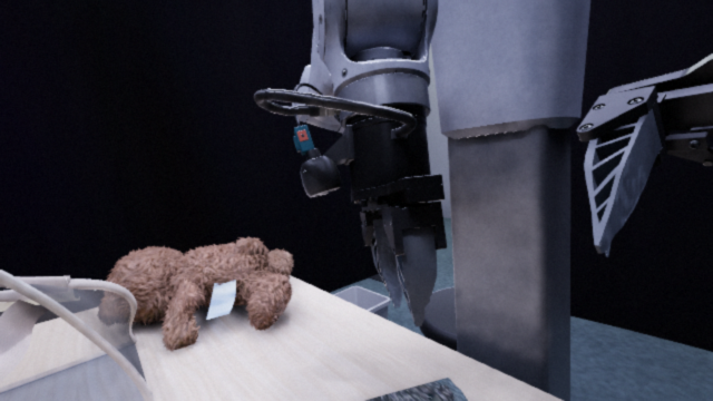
What's the 3D distance the brown teddy bear located at column 224, row 276 to point column 383, row 368? No need to be exact. That's roughly 30 cm.
How far apart are point column 609, row 1 and point column 62, row 285 in real space, point to point? No need to be exact. approx 194 cm
What distance is the brown teddy bear located at column 224, row 276 from the camera at? No need to be exact. It's about 53 cm away.
Point column 62, row 285 closer than 20 cm to the lens? (Y/N) N
Is it point column 692, row 137 or point column 609, row 1 that's farther from the camera? Point column 609, row 1 is further away.
